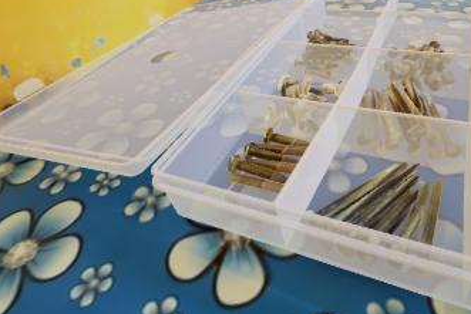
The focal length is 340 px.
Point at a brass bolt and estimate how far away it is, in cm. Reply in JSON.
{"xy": [241, 181], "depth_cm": 16.3}
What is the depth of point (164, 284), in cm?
13.2
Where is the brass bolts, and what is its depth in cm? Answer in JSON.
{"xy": [279, 178], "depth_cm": 16.1}
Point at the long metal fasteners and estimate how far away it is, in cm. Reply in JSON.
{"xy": [367, 218], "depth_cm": 12.6}
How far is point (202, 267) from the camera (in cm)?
13.6
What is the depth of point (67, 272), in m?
0.141
